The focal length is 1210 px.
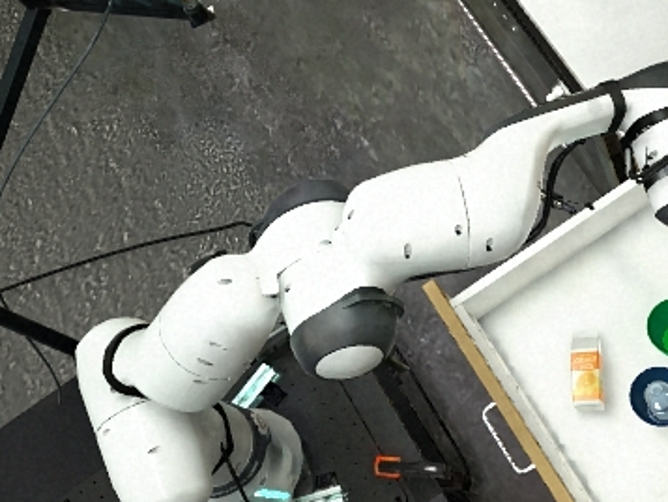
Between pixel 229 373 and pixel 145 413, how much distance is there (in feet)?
0.531

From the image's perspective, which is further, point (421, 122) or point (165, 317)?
point (421, 122)

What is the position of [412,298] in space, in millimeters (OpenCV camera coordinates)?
(168, 102, 2571)

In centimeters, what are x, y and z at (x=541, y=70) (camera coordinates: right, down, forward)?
(33.8, -29.5, 194.3)

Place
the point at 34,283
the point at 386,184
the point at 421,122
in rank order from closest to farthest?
the point at 386,184 → the point at 421,122 → the point at 34,283

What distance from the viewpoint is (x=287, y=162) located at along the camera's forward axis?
9.106 ft

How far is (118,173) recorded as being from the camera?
2921mm

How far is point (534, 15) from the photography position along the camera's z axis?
5.554 feet

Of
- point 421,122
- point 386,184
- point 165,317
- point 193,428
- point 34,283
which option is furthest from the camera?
point 34,283

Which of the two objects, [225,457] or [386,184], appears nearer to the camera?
[386,184]

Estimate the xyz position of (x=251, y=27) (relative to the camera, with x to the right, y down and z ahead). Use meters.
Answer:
(-0.197, -0.539, 2.921)

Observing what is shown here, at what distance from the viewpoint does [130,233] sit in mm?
2860

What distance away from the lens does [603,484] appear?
1626 mm

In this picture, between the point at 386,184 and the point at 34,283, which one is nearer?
the point at 386,184

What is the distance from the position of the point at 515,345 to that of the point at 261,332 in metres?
0.601

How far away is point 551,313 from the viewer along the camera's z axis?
5.649 feet

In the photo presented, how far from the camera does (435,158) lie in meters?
2.652

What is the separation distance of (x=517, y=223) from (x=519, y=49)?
3.184ft

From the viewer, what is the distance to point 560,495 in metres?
1.519

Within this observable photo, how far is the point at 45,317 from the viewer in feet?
9.406

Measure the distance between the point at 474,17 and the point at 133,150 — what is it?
1.139 metres

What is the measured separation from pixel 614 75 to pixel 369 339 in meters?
0.657

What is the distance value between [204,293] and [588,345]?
0.658 metres
